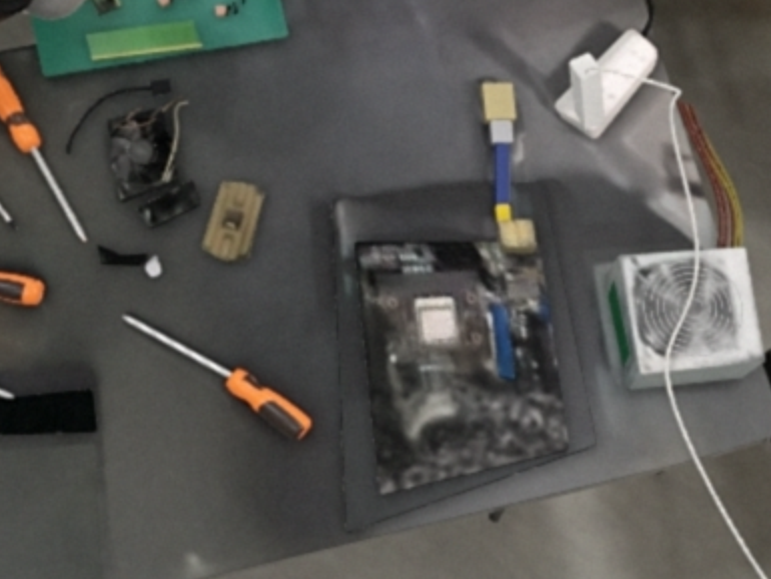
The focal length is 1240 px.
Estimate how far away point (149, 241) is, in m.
1.506
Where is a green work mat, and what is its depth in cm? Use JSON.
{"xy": [77, 57], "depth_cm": 153.1}
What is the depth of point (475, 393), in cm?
149.5
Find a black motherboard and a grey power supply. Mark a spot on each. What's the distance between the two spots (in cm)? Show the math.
Black motherboard: pixel (473, 301), depth ≈ 151.7 cm
Grey power supply: pixel (715, 345), depth ≈ 147.2 cm
Gap across the image ≈ 29.3 cm
Depth gap = 151.7 - 147.2 = 4.5 cm
Straight-line distance = sqrt(gap across the image^2 + depth gap^2) = sqrt(29.3^2 + 4.5^2) = 29.6 cm
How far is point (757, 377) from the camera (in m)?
1.555
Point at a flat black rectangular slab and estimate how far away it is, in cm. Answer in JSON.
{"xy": [453, 225], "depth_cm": 154.2}
